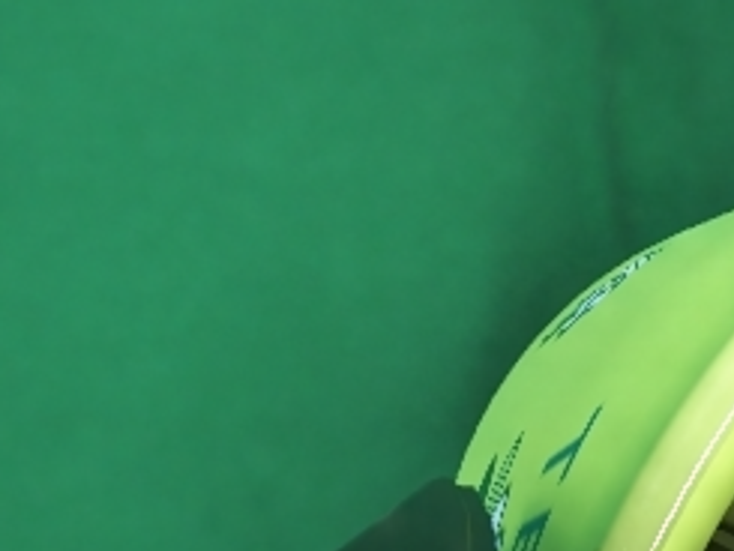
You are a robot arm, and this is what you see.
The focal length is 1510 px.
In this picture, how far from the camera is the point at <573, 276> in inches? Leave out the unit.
6.7

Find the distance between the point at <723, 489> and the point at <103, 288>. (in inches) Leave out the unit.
5.0

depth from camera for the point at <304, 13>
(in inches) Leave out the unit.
6.8

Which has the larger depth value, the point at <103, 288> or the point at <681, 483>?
point at <103, 288>

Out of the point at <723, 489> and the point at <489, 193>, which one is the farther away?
point at <489, 193>

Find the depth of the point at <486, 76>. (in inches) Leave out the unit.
6.7

